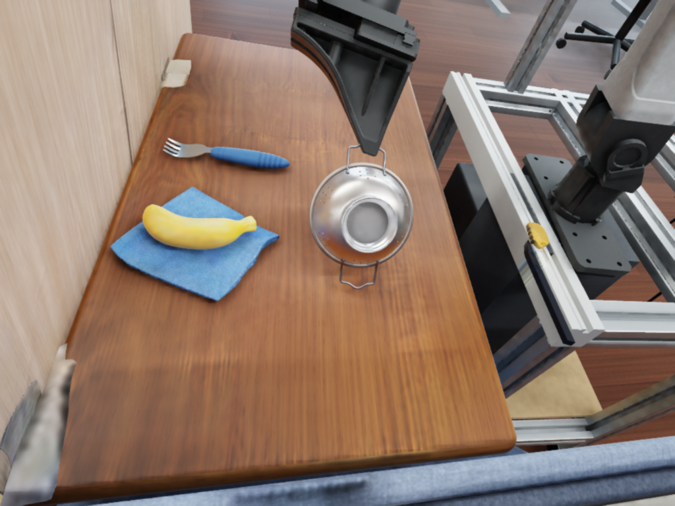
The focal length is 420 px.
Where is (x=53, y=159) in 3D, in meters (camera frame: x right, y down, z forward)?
(-0.201, -0.067, 0.298)

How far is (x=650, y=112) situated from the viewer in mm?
397

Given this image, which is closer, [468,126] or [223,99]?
[223,99]

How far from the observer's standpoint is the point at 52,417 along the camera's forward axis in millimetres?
294

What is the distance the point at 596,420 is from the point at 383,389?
0.71m

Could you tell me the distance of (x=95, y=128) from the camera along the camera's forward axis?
36.5 centimetres

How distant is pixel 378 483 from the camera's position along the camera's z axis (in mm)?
206

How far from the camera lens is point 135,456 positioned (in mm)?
291

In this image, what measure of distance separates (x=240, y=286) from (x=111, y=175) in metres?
0.17

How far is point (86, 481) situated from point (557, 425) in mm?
854

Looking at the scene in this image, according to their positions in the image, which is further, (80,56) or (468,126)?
(468,126)

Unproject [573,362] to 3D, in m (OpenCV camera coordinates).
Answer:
(0.522, 0.242, 0.931)

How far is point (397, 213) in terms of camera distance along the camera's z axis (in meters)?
0.36

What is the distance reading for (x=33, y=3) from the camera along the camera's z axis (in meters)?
0.26

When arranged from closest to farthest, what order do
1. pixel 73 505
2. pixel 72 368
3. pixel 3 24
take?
1. pixel 3 24
2. pixel 72 368
3. pixel 73 505

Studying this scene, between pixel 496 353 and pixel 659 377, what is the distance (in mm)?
971

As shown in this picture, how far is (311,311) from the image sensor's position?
389mm
